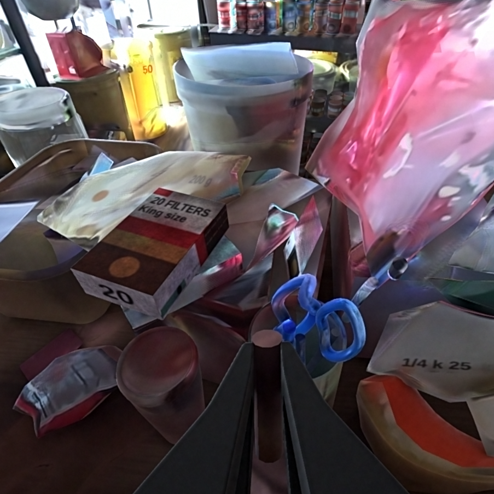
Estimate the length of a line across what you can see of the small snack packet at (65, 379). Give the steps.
Real span ~ 5.6 cm
Edge pixels: (51, 362), (92, 410)
Apparent span = sqrt((92 - 51)**2 + (410 - 362)**2) = 63 px
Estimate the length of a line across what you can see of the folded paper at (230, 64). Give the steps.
Real span ~ 13.5 cm
Edge pixels: (188, 67), (295, 62)
Apparent span = sqrt((295 - 188)**2 + (67 - 62)**2) = 107 px
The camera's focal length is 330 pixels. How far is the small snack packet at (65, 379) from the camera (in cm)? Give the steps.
Depth = focal length * real span / apparent span = 330 * 5.6 / 63 = 29.3 cm
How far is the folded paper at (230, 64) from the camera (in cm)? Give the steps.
Depth = focal length * real span / apparent span = 330 * 13.5 / 107 = 41.6 cm
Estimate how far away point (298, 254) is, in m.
0.256
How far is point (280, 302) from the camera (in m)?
0.194
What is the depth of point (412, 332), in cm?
24.5
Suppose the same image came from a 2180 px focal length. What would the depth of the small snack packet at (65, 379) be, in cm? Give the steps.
Depth = focal length * real span / apparent span = 2180 * 5.6 / 63 = 193.8 cm
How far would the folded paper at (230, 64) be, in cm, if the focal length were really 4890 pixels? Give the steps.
Depth = focal length * real span / apparent span = 4890 * 13.5 / 107 = 617.0 cm
